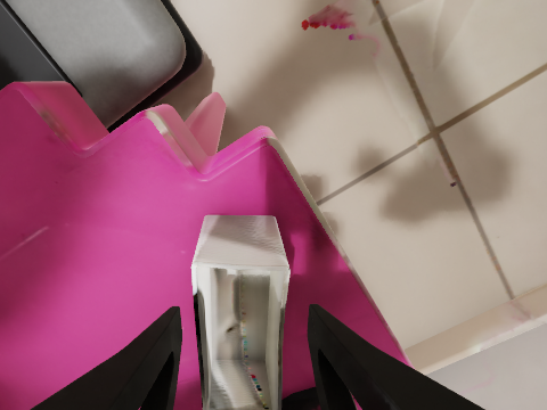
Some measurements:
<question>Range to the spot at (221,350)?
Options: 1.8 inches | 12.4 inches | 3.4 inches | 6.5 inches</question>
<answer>6.5 inches</answer>
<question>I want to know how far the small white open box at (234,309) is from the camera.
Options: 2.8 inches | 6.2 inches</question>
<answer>6.2 inches</answer>
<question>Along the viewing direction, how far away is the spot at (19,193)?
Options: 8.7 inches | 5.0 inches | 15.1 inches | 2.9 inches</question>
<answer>5.0 inches</answer>
